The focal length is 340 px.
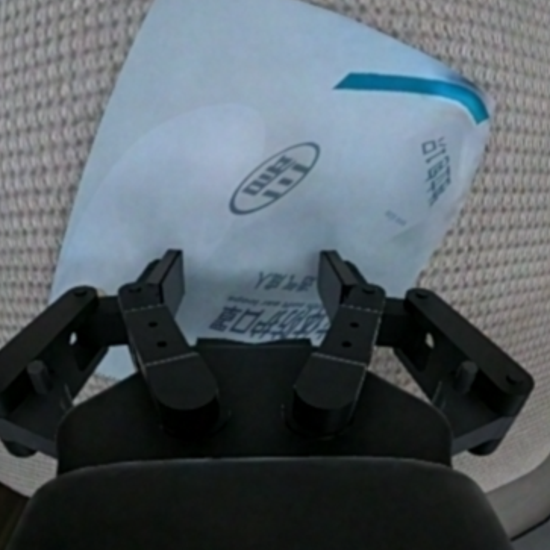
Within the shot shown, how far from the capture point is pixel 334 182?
143 mm

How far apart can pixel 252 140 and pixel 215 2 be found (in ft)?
0.220

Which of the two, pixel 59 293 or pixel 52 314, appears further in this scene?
pixel 59 293

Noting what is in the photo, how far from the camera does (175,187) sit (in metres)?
0.136

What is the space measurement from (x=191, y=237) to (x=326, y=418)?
0.106 metres

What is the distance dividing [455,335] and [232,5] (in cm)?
15.3

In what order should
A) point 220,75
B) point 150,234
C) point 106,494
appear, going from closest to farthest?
point 106,494, point 220,75, point 150,234

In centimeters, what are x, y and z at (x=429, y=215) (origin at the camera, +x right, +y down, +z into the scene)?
(8.0, -2.7, 16.1)

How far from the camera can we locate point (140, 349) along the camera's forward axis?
7.3 centimetres

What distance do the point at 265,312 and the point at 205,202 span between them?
6.2 cm

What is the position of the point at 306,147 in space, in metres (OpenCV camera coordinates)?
(0.014, -0.053, 0.134)

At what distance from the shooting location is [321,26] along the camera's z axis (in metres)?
0.116

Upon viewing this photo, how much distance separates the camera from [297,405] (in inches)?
2.44

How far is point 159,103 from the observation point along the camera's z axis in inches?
4.93

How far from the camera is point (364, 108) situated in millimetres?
131

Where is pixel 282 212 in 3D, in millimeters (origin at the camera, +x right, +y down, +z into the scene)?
(3, -27, 144)

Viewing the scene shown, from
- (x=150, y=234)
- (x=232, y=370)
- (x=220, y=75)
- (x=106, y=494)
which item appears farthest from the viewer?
(x=150, y=234)

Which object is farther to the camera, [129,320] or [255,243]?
[255,243]

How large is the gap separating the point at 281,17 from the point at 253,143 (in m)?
0.059

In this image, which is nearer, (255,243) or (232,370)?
(232,370)

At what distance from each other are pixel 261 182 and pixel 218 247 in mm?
34

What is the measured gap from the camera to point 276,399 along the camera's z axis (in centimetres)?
7.1

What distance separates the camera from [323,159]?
0.451 ft
